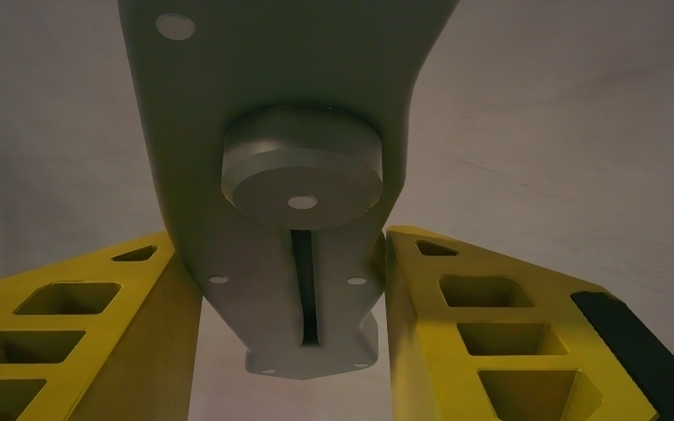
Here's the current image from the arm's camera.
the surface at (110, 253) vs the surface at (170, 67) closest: The surface at (170, 67)
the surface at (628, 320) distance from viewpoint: 8 centimetres
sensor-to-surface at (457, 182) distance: 23 centimetres
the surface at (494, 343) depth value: 8 centimetres
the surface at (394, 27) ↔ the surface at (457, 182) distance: 18 centimetres
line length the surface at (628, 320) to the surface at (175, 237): 6 centimetres
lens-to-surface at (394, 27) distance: 6 centimetres
